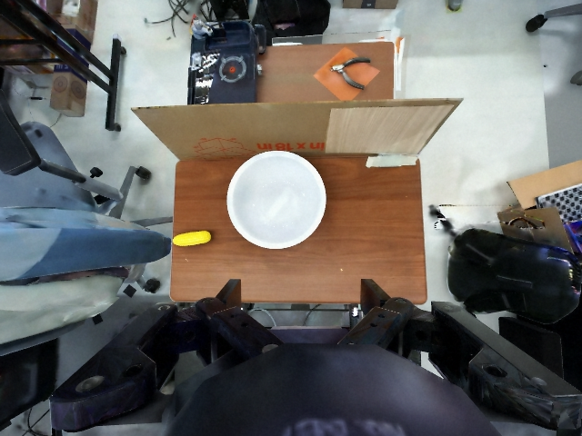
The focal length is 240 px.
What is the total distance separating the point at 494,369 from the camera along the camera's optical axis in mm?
71

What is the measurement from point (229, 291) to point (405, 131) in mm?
502

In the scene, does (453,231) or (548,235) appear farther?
(453,231)

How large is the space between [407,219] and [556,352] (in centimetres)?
108.1

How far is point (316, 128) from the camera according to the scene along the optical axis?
500mm

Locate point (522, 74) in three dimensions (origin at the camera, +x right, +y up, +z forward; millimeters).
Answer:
(1297, 803, 1349)

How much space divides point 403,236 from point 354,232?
0.367ft

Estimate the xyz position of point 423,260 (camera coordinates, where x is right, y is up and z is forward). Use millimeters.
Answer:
(300, -96, 546)

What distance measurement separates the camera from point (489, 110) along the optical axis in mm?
1341

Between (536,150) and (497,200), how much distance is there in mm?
352

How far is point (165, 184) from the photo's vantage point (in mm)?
1407

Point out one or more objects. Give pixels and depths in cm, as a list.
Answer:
- black rucksack (552, 277): 87.7 cm
- yellow toy corn (187, 240): 55.1 cm
- jacket (62, 250): 59.9 cm
- kitchen hob (237, 47): 71.9 cm
- white bowl (265, 187): 57.7 cm
- brown cardboard (237, 129): 50.6 cm

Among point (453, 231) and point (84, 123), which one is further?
point (84, 123)

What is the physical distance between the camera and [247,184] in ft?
1.811

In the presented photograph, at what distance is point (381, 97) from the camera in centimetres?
69.9

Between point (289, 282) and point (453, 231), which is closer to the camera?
point (289, 282)

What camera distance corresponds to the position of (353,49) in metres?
0.718

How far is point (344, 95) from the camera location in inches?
27.78
